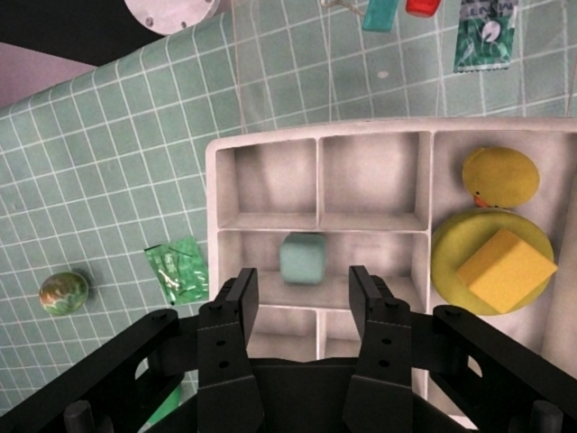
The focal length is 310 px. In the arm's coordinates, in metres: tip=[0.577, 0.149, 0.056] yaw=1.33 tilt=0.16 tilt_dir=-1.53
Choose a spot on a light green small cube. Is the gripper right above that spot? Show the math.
Light green small cube: at (305, 258)
Where the gripper would land: (312, 257)
Offset right in the image ≈ -0.005 m
Offset up in the image ≈ -0.001 m
Image right, in the arm's axes = (cos(yaw), sin(yaw)) = (cos(1.33), sin(1.33)) = (0.238, 0.971)
Image up, in the arm's axes = (-sin(yaw), cos(yaw)) = (-0.971, 0.238)
Move = offset right * image right + offset up * image up = -0.005 * (0.238, 0.971) + (-0.001) * (-0.971, 0.238) = (0.000, -0.005) m
Goal = tip + move = (0.577, 0.149) + (0.000, -0.005) = (0.577, 0.144) m
Length of the move = sqrt(0.000^2 + (-0.005)^2) = 0.005 m
Lined up (within 0.02 m)? 0.005 < 0.02, so yes
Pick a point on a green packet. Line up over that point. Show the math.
Green packet: at (191, 275)
Where the gripper would land: (312, 257)
Offset right in the image ≈ -0.209 m
Offset up in the image ≈ -0.126 m
Image right, in the arm's axes = (cos(yaw), sin(yaw)) = (cos(1.33), sin(1.33)) = (0.238, 0.971)
Image up, in the arm's axes = (-sin(yaw), cos(yaw)) = (-0.971, 0.238)
Move = offset right * image right + offset up * image up = -0.209 * (0.238, 0.971) + (-0.126) * (-0.971, 0.238) = (0.073, -0.233) m
Goal = tip + move = (0.577, 0.149) + (0.073, -0.233) = (0.650, -0.084) m
Length of the move = sqrt(0.073^2 + (-0.233)^2) = 0.244 m
Already lined up (within 0.02 m)? 0.244 >= 0.02, so no
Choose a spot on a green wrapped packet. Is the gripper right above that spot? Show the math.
Green wrapped packet: at (488, 35)
Where the gripper would land: (312, 257)
Offset right in the image ≈ 0.111 m
Offset up in the image ≈ 0.131 m
Image right, in the arm's axes = (cos(yaw), sin(yaw)) = (cos(1.33), sin(1.33)) = (0.238, 0.971)
Image up, in the arm's axes = (-sin(yaw), cos(yaw)) = (-0.971, 0.238)
Move = offset right * image right + offset up * image up = 0.111 * (0.238, 0.971) + 0.131 * (-0.971, 0.238) = (-0.101, 0.139) m
Goal = tip + move = (0.577, 0.149) + (-0.101, 0.139) = (0.476, 0.288) m
Length of the move = sqrt((-0.101)^2 + 0.139^2) = 0.172 m
Lined up (within 0.02 m)? 0.172 >= 0.02, so no
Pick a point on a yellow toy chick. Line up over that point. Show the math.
Yellow toy chick: at (506, 182)
Where the gripper would land: (312, 257)
Offset right in the image ≈ 0.096 m
Offset up in the image ≈ 0.046 m
Image right, in the arm's axes = (cos(yaw), sin(yaw)) = (cos(1.33), sin(1.33)) = (0.238, 0.971)
Image up, in the arm's axes = (-sin(yaw), cos(yaw)) = (-0.971, 0.238)
Move = offset right * image right + offset up * image up = 0.096 * (0.238, 0.971) + 0.046 * (-0.971, 0.238) = (-0.022, 0.104) m
Goal = tip + move = (0.577, 0.149) + (-0.022, 0.104) = (0.555, 0.253) m
Length of the move = sqrt((-0.022)^2 + 0.104^2) = 0.106 m
Already lined up (within 0.02 m)? 0.106 >= 0.02, so no
